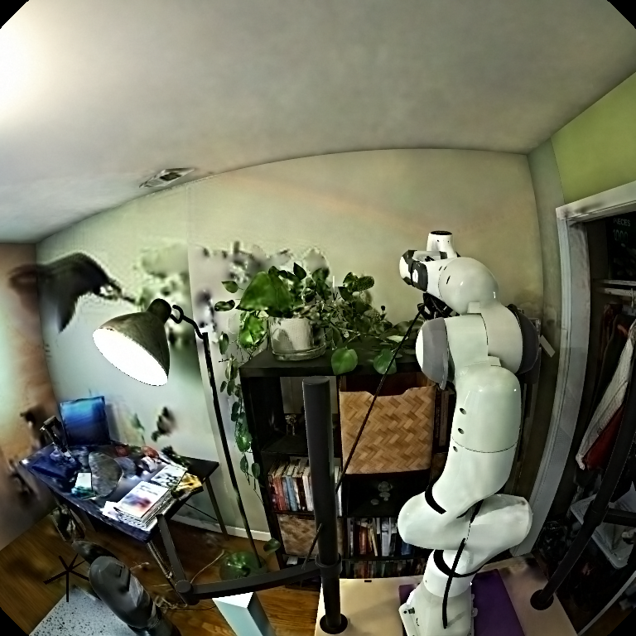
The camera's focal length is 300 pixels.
Q: Find the depth of the green trailing plant at (310, 316). Tell me briefly.
A: 1.085m or so.
Q: How far does the camera sit from pixel (139, 99)? Tell me briefly.
A: Depth: 0.636m.
Q: Where along the depth axis is pixel (455, 436), counting from the camera? Tell me briefly.
A: It's roughly 0.380m from the lens.
Q: Nearer to camera: pixel (373, 298), or pixel (363, 277)? Tell me briefly.
A: pixel (363, 277)
Q: Okay, pixel (165, 506) versus pixel (166, 52): which one's closer to the camera? Tell me briefly.
A: Pixel (166, 52) sits closer.
Q: Pixel (169, 573) — depth? Tell me briefly.
A: 1.041m from the camera.
